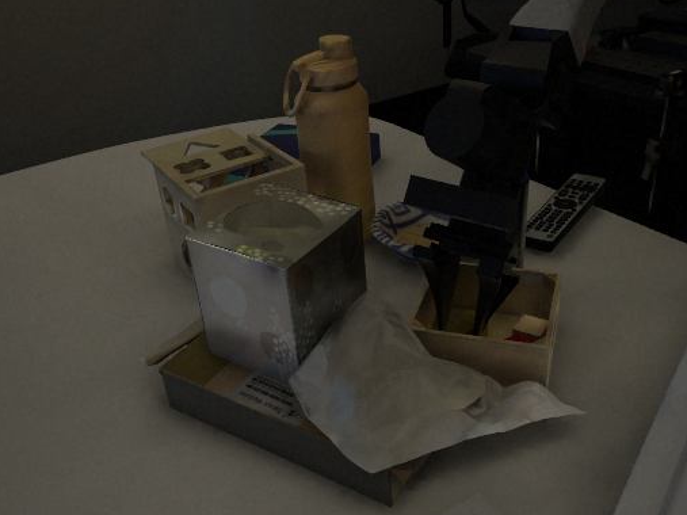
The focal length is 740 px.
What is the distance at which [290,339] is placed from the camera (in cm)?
62.0

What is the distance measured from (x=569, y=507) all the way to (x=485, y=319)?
0.21 metres

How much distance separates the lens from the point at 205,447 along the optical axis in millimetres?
666

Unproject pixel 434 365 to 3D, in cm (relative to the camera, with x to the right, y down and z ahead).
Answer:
(8.1, 9.6, 65.9)

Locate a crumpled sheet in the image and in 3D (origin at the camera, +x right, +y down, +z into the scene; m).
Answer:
(366, 405), at (0.019, 0.123, 0.612)

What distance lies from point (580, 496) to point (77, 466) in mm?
430

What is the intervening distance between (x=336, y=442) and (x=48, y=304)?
0.48 metres

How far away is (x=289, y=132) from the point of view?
121.7 centimetres

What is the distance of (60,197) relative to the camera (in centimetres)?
117.7

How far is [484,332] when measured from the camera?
75.6 cm

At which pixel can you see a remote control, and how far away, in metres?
(544, 231), 0.918 metres

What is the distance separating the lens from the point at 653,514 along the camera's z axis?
44.4 cm

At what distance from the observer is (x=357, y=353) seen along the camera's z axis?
64.6 cm

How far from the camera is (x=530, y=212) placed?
39.72 inches

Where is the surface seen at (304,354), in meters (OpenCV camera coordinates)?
(-0.034, 0.083, 0.635)

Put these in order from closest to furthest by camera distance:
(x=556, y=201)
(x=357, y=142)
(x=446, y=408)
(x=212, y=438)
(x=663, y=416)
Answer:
(x=663, y=416) → (x=446, y=408) → (x=212, y=438) → (x=357, y=142) → (x=556, y=201)

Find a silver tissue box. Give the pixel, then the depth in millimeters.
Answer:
[281,271], 581 millimeters

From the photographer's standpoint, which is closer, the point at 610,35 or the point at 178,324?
the point at 178,324

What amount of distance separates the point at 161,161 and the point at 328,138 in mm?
203

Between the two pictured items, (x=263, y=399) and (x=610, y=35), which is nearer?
(x=263, y=399)

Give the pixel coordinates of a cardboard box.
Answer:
(256,411)
